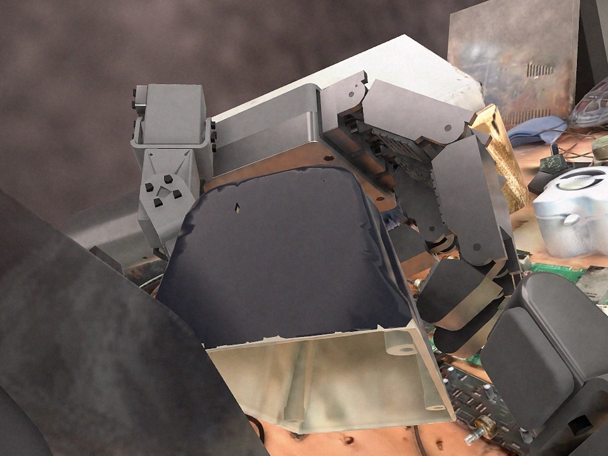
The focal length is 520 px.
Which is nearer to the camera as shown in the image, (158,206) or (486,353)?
(486,353)

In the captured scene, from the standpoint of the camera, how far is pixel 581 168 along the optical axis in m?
0.56

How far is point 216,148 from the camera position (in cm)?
26.5

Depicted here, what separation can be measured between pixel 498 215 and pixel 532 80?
0.83 metres

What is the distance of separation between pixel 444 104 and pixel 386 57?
48.3 cm

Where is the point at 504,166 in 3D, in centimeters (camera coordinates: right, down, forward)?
(22.8, -6.9, 58.3)

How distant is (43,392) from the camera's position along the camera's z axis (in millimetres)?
17

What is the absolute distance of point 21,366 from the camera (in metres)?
0.02

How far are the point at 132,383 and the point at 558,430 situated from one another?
94 mm

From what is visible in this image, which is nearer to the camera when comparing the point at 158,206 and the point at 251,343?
the point at 251,343

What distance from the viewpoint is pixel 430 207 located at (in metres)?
0.27

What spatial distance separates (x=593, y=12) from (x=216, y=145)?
0.96 metres

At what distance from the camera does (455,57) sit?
1048 mm

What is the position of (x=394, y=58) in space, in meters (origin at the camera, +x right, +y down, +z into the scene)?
(0.114, -0.214, 0.653)

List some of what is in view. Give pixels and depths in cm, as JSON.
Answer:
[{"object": "whitish rounded plastic housing", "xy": [571, 198], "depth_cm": 51.9}, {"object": "dark tapered casing", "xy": [311, 251], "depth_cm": 12.3}]

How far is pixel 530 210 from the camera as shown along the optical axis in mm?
678

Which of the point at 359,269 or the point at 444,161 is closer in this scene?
the point at 359,269

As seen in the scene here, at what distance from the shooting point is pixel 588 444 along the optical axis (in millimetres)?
87
